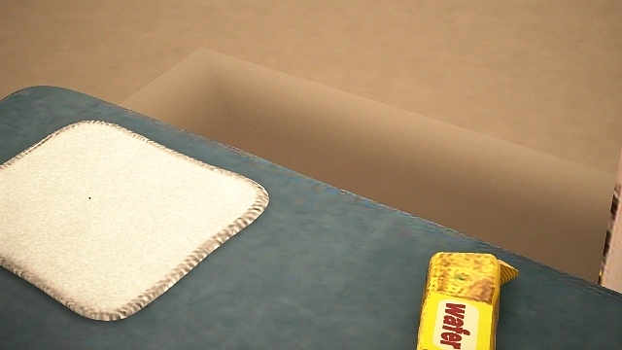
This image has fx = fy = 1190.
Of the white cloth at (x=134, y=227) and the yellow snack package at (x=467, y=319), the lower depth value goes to the yellow snack package.
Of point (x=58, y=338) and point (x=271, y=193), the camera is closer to point (x=58, y=338).
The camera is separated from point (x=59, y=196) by 106.0 centimeters.
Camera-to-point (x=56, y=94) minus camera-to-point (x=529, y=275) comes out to 22.5 centimeters.
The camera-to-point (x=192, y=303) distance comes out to 95.2 centimeters.
